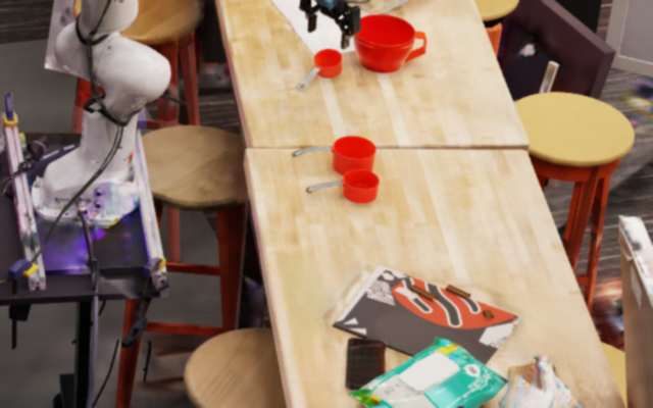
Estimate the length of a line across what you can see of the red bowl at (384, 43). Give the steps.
Actual span ≈ 16.9 cm
Edge pixels: (353, 43), (426, 43)
Apparent span = 426 - 353 = 73 px
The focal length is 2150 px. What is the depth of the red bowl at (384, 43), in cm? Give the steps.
Depth = focal length · actual span / apparent span = 2150 · 16.9 / 73 = 497.7 cm
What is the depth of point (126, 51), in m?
4.254
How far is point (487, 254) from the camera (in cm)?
418.3
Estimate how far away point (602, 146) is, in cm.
512.3
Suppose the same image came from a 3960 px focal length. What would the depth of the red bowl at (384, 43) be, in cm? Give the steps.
Depth = focal length · actual span / apparent span = 3960 · 16.9 / 73 = 916.8 cm
